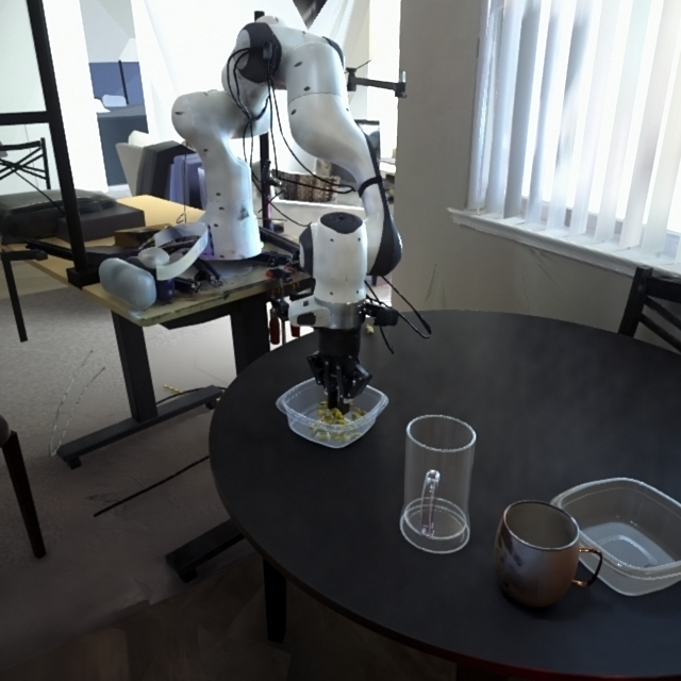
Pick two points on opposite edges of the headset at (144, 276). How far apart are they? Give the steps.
Actual size ≈ 24.8 cm
Edge pixels: (110, 294), (207, 244)
Size in pixels = √((207 - 110)² + (294 - 244)²) = 109 px
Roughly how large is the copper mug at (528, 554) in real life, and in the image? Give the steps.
Actual size ≈ 11.1 cm
Edge pixels: (495, 571), (579, 530)
Size in pixels = √((579 - 495)² + (571 - 530)²) = 93 px
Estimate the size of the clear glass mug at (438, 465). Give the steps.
Actual size ≈ 18.3 cm
Edge pixels: (433, 553), (441, 415)
Size in pixels = √((441 - 433)² + (553 - 415)²) = 138 px
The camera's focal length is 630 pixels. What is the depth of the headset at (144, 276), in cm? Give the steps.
Depth = focal length · actual size / size in pixels = 630 · 24.8 / 109 = 143.3 cm
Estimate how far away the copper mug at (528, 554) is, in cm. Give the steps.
Depth = focal length · actual size / size in pixels = 630 · 11.1 / 93 = 75.2 cm
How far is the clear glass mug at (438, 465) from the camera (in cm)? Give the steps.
Depth = focal length · actual size / size in pixels = 630 · 18.3 / 138 = 83.5 cm
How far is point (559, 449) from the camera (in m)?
1.056
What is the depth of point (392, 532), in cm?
87.4
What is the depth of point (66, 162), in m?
1.434
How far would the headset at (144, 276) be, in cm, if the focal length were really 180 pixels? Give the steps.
Depth = focal length · actual size / size in pixels = 180 · 24.8 / 109 = 41.0 cm
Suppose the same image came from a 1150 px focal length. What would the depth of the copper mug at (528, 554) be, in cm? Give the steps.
Depth = focal length · actual size / size in pixels = 1150 · 11.1 / 93 = 137.3 cm
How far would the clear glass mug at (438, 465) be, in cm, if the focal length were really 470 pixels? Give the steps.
Depth = focal length · actual size / size in pixels = 470 · 18.3 / 138 = 62.3 cm
